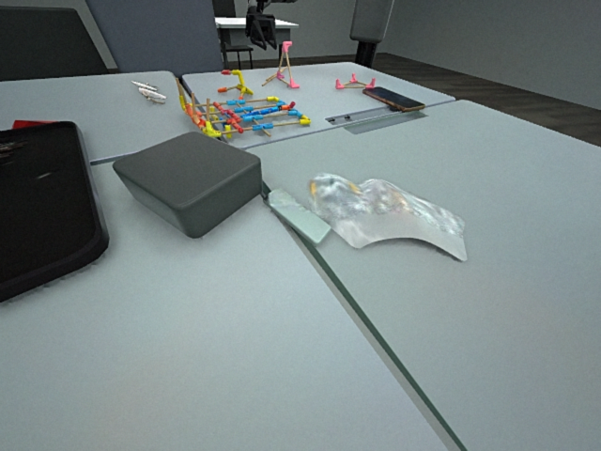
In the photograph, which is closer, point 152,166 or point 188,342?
point 188,342

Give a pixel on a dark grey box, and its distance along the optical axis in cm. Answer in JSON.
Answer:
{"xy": [214, 179], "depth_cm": 21.5}

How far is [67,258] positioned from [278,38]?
232.9cm

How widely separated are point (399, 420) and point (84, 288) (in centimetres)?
27.3

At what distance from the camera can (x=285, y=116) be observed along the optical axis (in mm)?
461

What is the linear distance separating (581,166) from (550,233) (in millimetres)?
263

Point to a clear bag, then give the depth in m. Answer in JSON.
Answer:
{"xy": [392, 209], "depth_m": 0.258}

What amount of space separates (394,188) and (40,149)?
52.1 cm

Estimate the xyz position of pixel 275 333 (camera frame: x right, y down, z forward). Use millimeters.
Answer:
(-20, 88, 168)

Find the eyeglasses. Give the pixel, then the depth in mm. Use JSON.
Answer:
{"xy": [151, 92], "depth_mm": 472}

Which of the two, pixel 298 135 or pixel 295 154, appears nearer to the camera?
pixel 295 154

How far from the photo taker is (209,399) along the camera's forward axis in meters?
0.138

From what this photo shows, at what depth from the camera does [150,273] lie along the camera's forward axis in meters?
0.196

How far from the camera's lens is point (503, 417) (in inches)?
5.53

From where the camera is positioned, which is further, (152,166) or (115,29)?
(115,29)

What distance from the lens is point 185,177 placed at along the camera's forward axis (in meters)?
0.215

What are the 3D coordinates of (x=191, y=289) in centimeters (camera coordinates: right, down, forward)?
(-10.0, 5.9, 18.8)

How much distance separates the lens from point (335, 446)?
127 millimetres

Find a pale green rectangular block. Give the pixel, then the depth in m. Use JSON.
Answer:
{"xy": [289, 213], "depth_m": 0.247}

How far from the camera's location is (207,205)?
0.209 metres

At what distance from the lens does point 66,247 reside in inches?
7.74
